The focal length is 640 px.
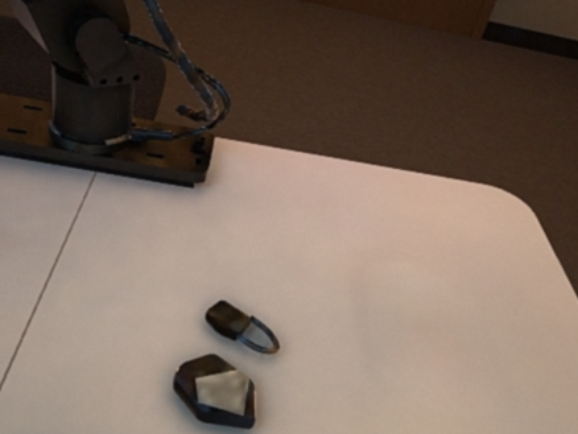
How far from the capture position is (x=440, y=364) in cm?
43.0

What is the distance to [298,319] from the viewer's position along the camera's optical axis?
43.6 centimetres

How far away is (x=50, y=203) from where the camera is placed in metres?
0.48

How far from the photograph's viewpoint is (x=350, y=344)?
1.402ft

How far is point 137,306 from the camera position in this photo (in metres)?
0.42

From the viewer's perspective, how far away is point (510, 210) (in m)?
0.61

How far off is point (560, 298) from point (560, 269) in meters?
0.04

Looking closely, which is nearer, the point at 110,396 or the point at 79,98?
the point at 110,396

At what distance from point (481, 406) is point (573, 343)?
11.4cm

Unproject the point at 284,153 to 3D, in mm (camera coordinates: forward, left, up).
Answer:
(604, 4, 60)

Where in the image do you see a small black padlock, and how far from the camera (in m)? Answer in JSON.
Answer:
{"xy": [232, 319], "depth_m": 0.409}

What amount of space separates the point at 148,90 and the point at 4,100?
692mm

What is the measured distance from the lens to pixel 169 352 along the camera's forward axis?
392 millimetres

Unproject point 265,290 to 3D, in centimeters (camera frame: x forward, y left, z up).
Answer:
(45.2, 1.6, -5.2)

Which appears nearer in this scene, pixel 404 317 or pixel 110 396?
pixel 110 396

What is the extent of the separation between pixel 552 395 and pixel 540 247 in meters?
0.17

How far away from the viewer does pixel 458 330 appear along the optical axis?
18.11 inches

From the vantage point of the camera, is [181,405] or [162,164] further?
[162,164]
